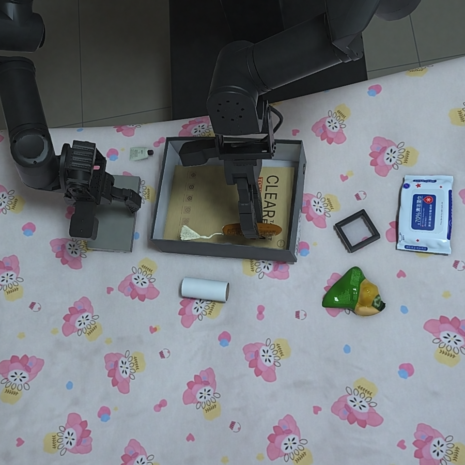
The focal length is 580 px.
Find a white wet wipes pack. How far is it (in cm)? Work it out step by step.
Position in the image: (427, 194)
Endpoints: (424, 251), (426, 175)
Size in the image = sqrt((426 - 424)**2 + (251 - 175)**2) = 76 px
Physical size ~ 16.3 cm
Distance = focal length * physical size / size in the image = 580 * 16.3 / 76 = 124.4 cm
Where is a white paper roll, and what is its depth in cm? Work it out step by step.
Position in the image: (189, 283)
Endpoints: (181, 286), (229, 292)
Size in the image = sqrt((229 - 181)**2 + (292 - 286)**2) = 48 px
Physical size ~ 10.7 cm
Distance = focal length * physical size / size in the image = 580 * 10.7 / 48 = 129.3 cm
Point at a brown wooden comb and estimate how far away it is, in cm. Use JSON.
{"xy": [186, 232], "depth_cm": 121.8}
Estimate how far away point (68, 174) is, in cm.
111.2
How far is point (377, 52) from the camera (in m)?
1.98
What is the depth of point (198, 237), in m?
1.21
